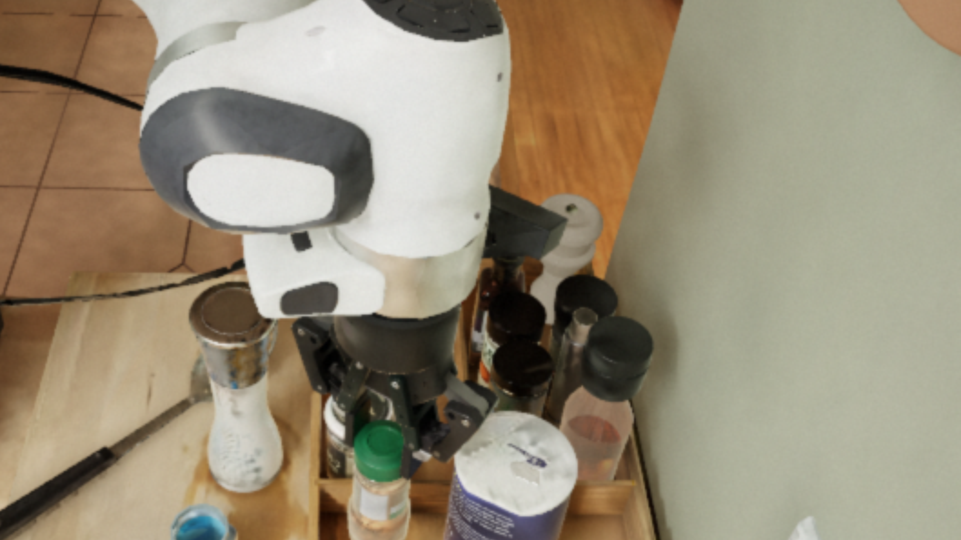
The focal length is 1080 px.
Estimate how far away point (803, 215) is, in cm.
63.2
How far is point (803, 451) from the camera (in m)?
0.62
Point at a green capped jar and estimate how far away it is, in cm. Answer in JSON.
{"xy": [369, 524], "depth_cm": 76.4}
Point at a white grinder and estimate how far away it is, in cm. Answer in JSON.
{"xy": [244, 470], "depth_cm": 88.2}
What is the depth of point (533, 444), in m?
0.77
